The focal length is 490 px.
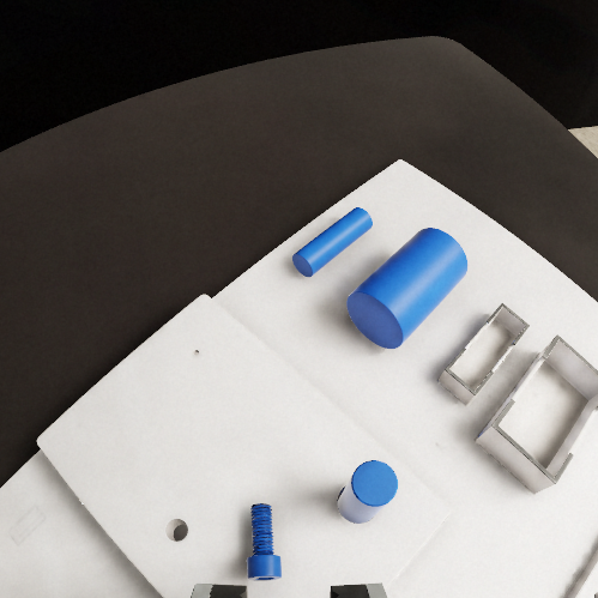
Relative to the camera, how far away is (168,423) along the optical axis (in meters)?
0.195

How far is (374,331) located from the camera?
0.748ft

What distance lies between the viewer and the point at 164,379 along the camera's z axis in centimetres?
20.7

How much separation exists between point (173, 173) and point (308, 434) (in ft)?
0.666

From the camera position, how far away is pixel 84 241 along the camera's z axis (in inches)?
11.00

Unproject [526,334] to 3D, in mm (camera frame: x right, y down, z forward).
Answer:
(121, 15, 243)

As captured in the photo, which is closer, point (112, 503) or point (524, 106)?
point (112, 503)

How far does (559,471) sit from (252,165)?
0.252 meters

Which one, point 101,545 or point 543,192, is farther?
point 543,192

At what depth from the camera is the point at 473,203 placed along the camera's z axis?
306 mm

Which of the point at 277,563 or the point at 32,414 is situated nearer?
the point at 277,563

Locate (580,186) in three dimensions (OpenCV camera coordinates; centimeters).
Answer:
(21.2, -9.6, 33.0)

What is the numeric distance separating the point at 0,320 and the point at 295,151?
0.705 ft

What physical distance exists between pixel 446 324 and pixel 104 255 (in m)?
0.194

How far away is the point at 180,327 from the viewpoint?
0.728 ft

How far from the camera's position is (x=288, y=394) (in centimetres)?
20.4

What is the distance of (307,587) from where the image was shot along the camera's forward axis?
15.9 cm
